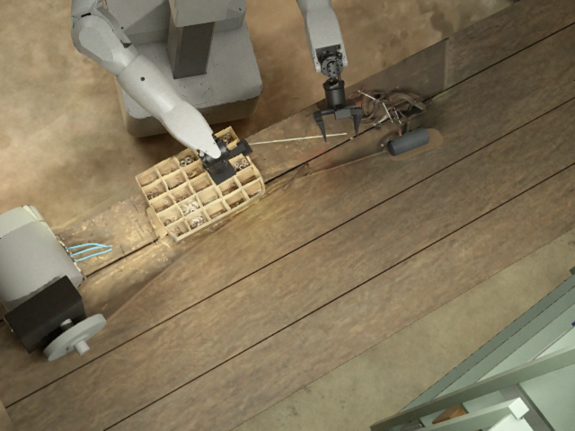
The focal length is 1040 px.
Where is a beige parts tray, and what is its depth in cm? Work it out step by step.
Position in the image: (223, 201)
Edges: (180, 152), (216, 220)
Apparent size = sqrt((216 - 180)**2 + (220 - 152)**2) = 77 px
Actual size ~ 23.2 cm
Distance = focal length * actual size / apparent size = 1040 * 23.2 / 77 = 313.4 cm
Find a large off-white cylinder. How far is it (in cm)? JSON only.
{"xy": [43, 267], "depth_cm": 265.1}
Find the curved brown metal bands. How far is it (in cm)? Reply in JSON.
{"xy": [397, 109], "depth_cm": 314.1}
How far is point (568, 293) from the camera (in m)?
3.391
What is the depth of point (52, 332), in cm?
273.6
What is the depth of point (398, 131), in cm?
314.6
